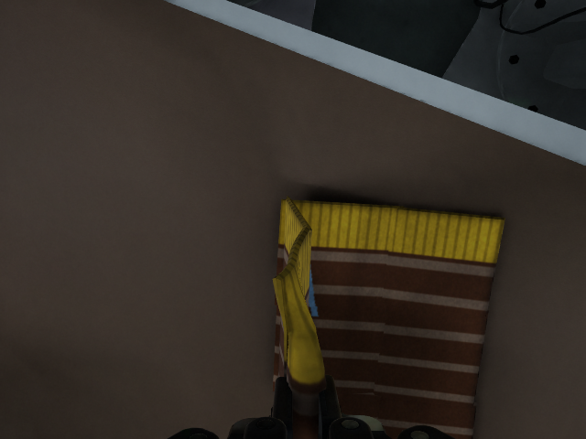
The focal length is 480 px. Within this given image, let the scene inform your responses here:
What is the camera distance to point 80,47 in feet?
1.138

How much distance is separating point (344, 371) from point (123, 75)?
0.911 feet

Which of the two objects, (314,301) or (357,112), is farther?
(314,301)

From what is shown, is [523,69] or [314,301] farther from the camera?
[523,69]

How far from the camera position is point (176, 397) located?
416mm

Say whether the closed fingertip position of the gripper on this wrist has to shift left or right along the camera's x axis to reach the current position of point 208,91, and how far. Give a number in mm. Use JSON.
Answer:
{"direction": "left", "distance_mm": 64}

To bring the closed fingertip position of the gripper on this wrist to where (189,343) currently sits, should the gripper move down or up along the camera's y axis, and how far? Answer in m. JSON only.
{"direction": "down", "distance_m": 0.035}

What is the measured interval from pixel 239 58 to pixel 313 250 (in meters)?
0.143

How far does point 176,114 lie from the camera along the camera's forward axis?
13.72 inches

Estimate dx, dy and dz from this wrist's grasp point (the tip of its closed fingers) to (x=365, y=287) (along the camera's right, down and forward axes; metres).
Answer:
(0.049, -0.018, 0.170)

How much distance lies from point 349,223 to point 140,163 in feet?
0.538

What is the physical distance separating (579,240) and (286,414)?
26.8cm

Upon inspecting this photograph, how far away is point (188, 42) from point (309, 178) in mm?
127

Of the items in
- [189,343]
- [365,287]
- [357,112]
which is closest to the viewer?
[357,112]

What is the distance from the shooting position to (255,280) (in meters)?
0.373

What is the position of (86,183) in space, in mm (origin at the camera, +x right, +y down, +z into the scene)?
(-162, -28, 375)

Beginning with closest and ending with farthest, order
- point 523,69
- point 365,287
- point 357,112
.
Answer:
point 357,112 < point 365,287 < point 523,69

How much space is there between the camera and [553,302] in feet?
1.111

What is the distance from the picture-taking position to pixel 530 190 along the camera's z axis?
321 mm

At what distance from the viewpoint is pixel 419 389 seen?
369 mm

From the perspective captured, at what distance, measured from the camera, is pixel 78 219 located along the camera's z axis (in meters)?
0.385

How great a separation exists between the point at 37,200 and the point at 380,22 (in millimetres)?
831

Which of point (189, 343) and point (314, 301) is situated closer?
point (314, 301)

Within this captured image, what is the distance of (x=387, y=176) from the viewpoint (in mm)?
335

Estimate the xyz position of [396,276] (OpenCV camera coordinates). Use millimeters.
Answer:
(76, 42, 348)

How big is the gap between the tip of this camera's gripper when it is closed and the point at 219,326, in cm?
21.9

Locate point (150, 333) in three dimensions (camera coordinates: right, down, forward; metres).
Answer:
(-0.120, 0.096, 0.402)
